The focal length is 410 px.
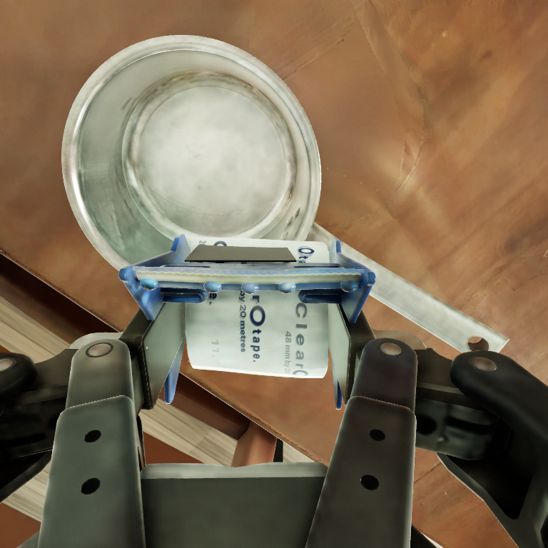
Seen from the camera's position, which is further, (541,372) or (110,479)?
(541,372)

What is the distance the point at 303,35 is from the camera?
0.287m

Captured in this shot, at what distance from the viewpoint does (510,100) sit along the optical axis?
0.300 meters

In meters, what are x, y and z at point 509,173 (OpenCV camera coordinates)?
(0.185, -0.079, 0.320)

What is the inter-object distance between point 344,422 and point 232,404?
361 millimetres

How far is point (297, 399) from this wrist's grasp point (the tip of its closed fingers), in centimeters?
29.0

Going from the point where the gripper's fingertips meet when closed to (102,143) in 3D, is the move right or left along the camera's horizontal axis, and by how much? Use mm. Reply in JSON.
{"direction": "left", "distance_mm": 108}

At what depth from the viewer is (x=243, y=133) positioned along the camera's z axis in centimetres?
30.5

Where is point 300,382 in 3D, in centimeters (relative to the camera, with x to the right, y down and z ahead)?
(2.6, 10.5, 39.6)

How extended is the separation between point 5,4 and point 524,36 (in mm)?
362

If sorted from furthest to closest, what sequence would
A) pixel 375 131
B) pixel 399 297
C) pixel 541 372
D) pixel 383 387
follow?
1. pixel 541 372
2. pixel 375 131
3. pixel 399 297
4. pixel 383 387

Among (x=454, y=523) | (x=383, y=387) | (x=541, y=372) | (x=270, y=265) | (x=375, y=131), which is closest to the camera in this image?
(x=383, y=387)

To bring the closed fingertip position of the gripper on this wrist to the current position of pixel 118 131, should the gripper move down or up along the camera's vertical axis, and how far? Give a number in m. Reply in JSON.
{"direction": "up", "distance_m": 0.110}

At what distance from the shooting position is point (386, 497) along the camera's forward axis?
5.3 centimetres

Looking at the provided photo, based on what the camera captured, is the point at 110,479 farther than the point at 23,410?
No

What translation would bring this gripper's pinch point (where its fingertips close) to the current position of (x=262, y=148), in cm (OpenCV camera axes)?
(-0.3, -10.5, 17.0)

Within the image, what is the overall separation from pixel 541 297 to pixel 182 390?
363mm

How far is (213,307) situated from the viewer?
13.4 centimetres

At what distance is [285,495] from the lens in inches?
2.39

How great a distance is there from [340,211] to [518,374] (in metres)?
0.261

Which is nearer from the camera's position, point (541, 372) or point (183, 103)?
point (183, 103)

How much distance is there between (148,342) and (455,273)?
0.314m

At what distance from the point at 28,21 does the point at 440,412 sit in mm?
355

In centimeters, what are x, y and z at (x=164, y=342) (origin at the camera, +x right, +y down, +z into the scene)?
(-3.1, 1.9, 11.6)

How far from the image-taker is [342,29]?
11.22 inches

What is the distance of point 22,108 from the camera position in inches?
12.09

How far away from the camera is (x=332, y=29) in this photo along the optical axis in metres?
0.285
